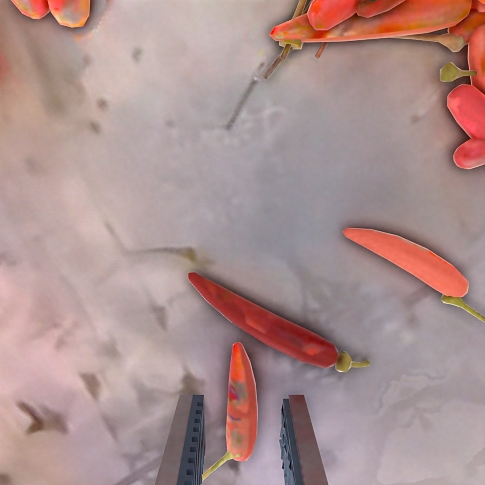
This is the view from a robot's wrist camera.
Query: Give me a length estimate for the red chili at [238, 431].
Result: 45 mm.
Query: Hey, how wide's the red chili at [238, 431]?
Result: 12 mm.
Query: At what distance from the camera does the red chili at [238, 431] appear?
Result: 152 mm.
